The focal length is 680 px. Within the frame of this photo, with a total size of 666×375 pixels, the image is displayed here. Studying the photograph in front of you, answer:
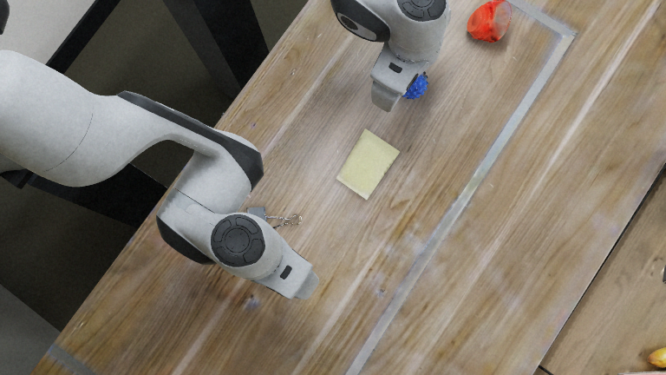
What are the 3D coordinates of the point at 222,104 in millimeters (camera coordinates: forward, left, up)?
(2235, 363, 272)

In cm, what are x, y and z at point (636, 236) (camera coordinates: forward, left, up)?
(127.4, -56.8, -9.2)

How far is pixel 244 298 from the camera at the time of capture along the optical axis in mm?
1243

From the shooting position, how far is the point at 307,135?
1296mm

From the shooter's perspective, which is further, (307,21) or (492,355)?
(307,21)

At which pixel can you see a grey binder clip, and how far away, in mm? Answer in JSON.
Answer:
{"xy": [261, 213], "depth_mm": 1262}

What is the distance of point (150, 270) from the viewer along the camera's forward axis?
1262 millimetres

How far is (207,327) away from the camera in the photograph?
1236 millimetres

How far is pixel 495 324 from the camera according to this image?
1212mm

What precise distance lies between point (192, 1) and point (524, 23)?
689 mm

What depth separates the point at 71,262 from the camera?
2.16 meters

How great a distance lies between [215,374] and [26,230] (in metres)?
1.25

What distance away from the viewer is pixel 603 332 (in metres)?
1.24

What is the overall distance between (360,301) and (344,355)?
0.10 metres

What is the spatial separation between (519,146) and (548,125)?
0.07m

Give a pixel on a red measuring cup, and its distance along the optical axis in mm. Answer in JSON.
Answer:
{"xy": [485, 27], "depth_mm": 1260}

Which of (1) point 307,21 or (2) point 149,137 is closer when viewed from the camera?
(2) point 149,137

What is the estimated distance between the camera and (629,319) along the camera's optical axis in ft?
4.09
